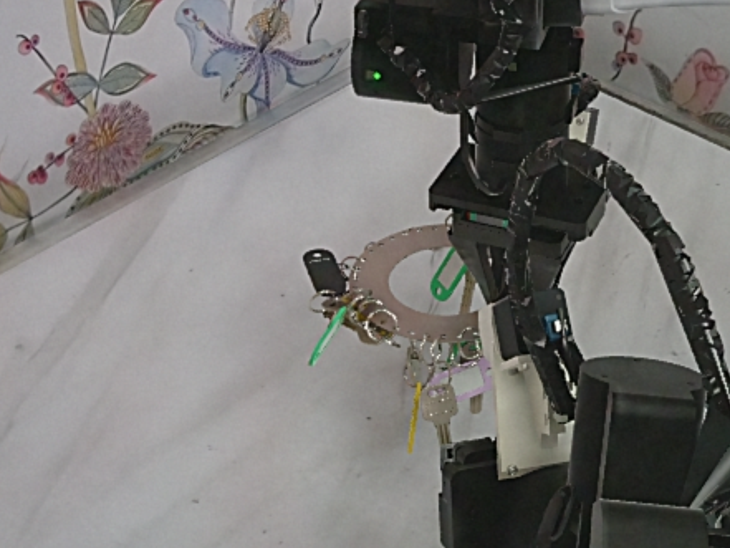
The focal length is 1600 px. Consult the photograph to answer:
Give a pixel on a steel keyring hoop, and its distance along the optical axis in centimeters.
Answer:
[368,285], 106.4 centimeters

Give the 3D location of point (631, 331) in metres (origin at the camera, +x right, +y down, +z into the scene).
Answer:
(0.199, 0.043, 1.200)

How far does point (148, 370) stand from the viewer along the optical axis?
3.761ft

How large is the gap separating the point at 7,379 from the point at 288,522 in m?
0.241

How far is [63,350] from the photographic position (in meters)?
1.160

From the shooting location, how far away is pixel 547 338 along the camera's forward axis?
0.771 metres

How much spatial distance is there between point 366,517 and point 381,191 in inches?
14.55

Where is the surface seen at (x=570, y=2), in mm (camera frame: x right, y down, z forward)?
(113, -149, 879)

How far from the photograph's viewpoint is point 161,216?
4.247ft

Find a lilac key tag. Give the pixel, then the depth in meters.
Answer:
(447, 396), 1.020 meters

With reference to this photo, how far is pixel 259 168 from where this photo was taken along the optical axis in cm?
135.4

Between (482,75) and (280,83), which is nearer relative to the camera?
(482,75)

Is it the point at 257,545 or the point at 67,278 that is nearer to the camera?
the point at 257,545

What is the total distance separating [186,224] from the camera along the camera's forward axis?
1.287 meters

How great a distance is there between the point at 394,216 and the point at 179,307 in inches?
8.11

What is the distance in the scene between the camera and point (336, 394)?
1133 mm

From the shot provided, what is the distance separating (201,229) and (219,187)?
0.195ft

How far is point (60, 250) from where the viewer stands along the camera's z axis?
49.33 inches

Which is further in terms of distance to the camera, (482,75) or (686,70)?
(686,70)
